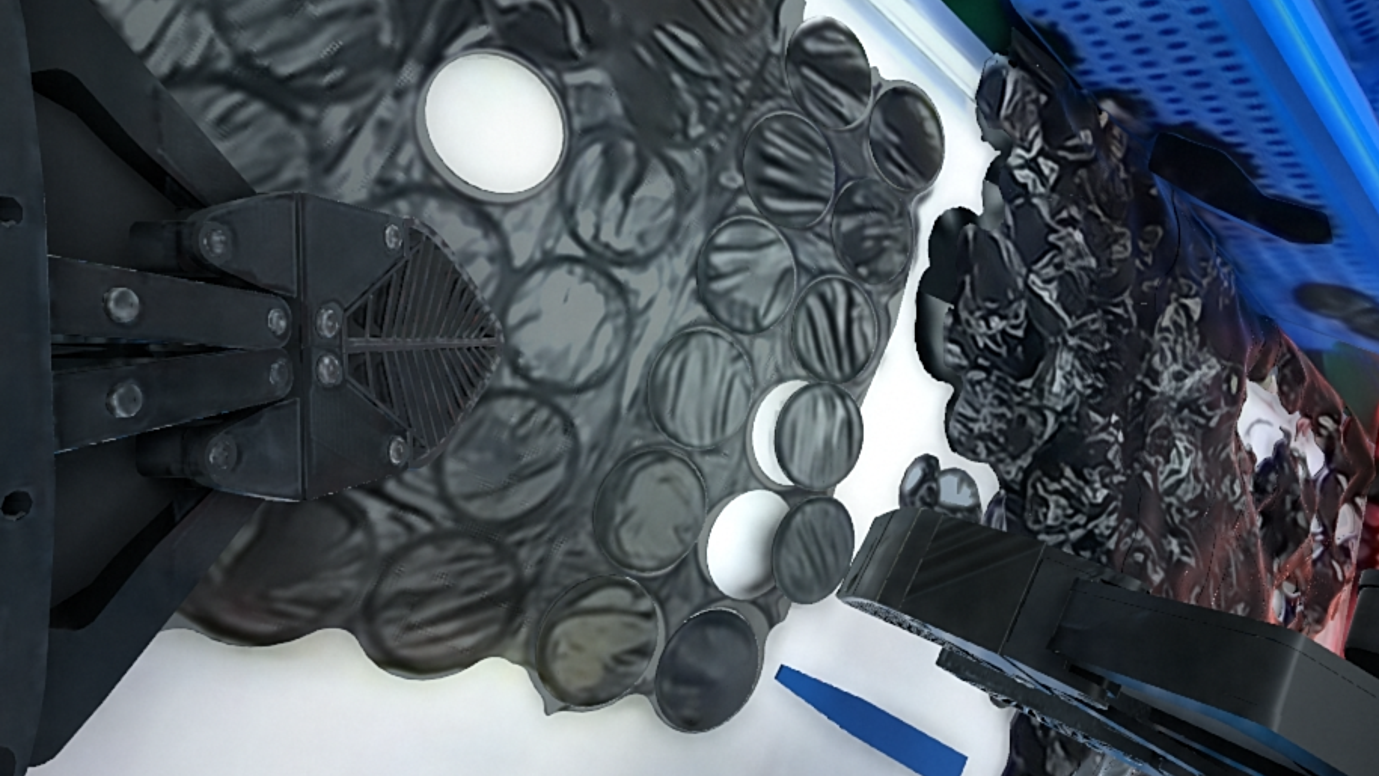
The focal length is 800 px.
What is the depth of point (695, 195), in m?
0.258
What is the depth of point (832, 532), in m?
0.292
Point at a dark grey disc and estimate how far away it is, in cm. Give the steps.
Pixel: (829, 424)
Opposite edges: (818, 381), (818, 490)
Size in pixels = 490 - 381 = 109 px
Physical size: about 3.9 cm
Depth = focal length * physical size / size in pixels = 800 * 3.9 / 109 = 28.6 cm
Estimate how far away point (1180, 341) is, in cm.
40.3
